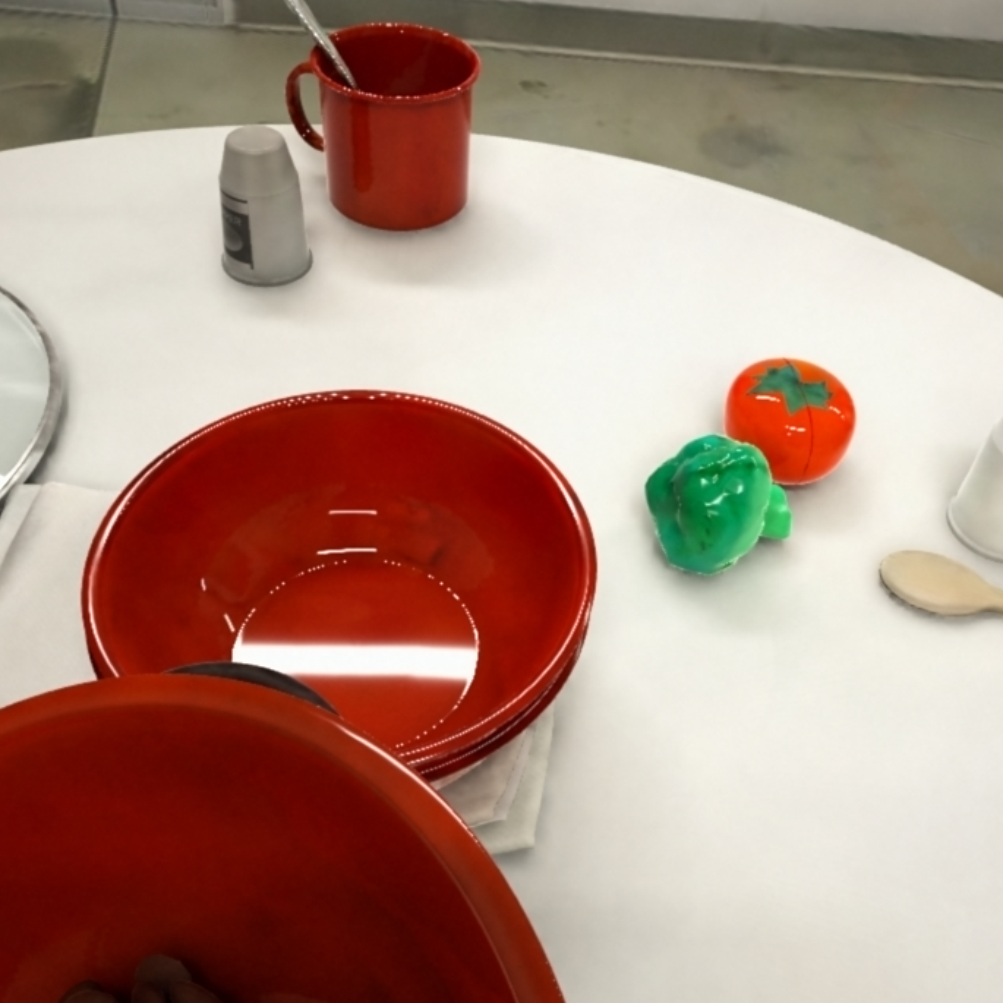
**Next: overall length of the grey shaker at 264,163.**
around 0.078 m

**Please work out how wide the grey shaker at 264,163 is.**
around 0.039 m

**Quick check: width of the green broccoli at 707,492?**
around 0.051 m

